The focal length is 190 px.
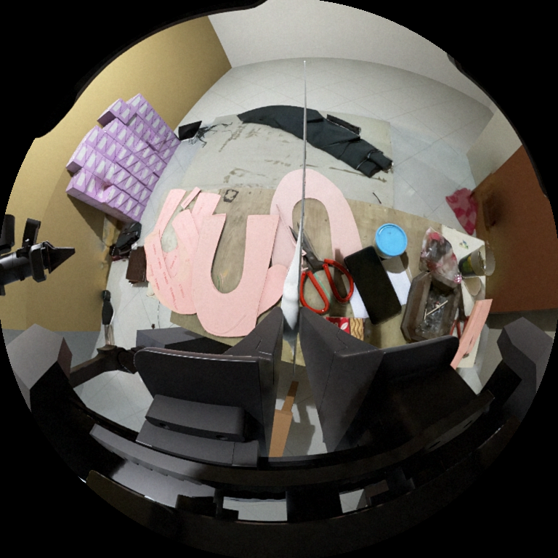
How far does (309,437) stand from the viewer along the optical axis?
87.6cm

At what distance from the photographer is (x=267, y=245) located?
1.452ft

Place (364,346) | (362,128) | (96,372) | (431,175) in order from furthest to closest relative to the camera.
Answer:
1. (362,128)
2. (431,175)
3. (96,372)
4. (364,346)

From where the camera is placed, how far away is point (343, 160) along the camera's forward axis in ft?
3.574

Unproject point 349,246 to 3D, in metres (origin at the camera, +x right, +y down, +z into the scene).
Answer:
(0.158, -0.072, 0.410)

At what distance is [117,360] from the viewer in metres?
0.338

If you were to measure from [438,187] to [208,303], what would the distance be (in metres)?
1.555

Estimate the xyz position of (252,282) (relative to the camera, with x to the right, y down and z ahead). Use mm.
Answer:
(-60, 9, 436)

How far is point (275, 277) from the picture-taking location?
16.78 inches

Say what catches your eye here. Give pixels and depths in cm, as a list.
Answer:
- white paper (394, 265): 38.4 cm
- black folded fabric (361, 157): 102.4 cm
- black smartphone (370, 264): 39.0 cm
- clear drinking glass (474, 269): 27.9 cm
- pink foam offcut sheet (185, 229): 50.2 cm

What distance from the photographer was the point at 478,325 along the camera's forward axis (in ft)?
0.955

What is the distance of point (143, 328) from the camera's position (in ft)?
3.945

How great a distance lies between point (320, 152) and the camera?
1.137 metres

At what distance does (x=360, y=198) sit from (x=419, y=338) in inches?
37.83

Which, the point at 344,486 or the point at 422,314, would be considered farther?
the point at 422,314

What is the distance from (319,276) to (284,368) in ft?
2.443

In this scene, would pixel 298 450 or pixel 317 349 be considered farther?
pixel 298 450

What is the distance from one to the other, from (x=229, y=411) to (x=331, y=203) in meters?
0.471
